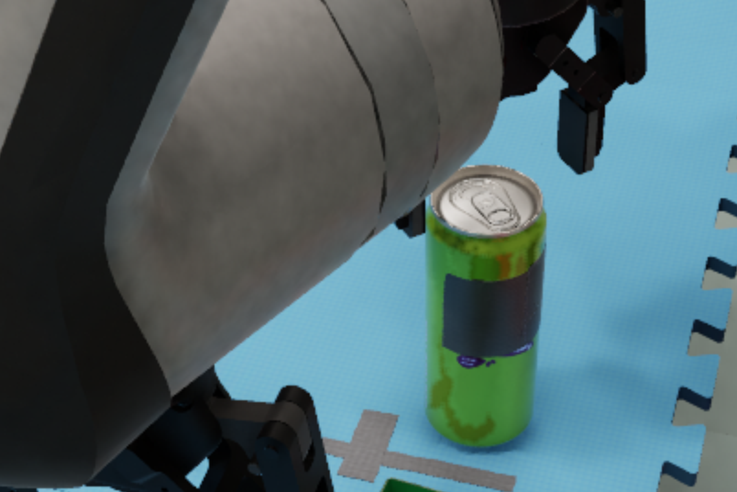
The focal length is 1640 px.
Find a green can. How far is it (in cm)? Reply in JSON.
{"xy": [461, 290], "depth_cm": 77.9}
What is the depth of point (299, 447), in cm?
52.5
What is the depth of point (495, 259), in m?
0.763
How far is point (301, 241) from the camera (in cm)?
34.5
